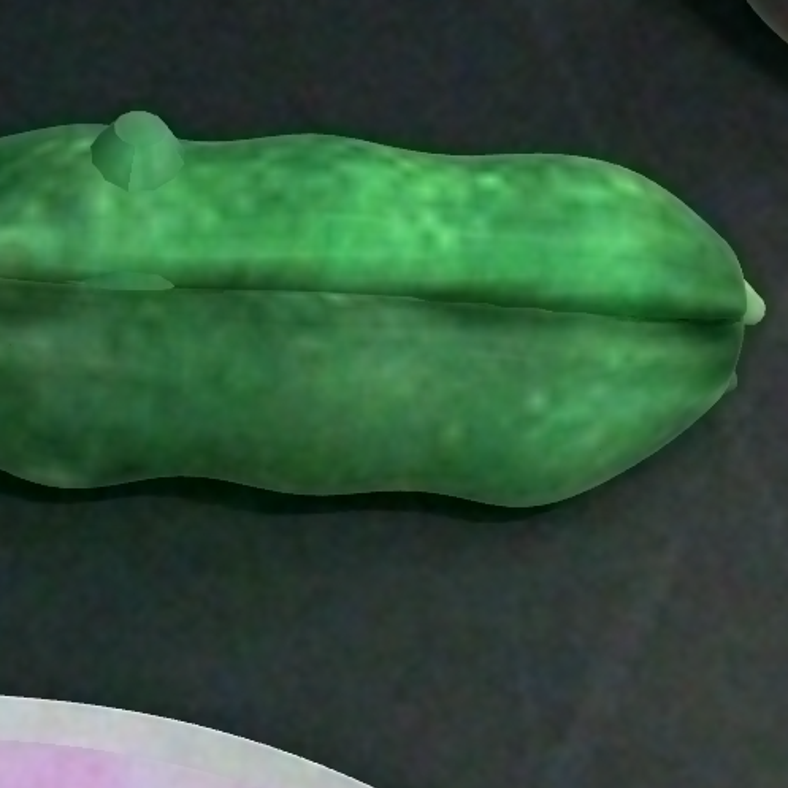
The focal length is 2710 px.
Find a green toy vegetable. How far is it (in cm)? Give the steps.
Pixel: (451, 270)
Edge pixels: (298, 494), (313, 133)
Span in pixels = √((313 - 298)² + (494 - 133)²) = 361 px
Actual span ≈ 3.3 cm
Distance from the camera = focal length × actual span / span in pixels = 2710 × 3.3 / 361 = 24.8 cm
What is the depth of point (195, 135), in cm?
30.1
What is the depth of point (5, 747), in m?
0.208
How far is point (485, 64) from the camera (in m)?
0.322
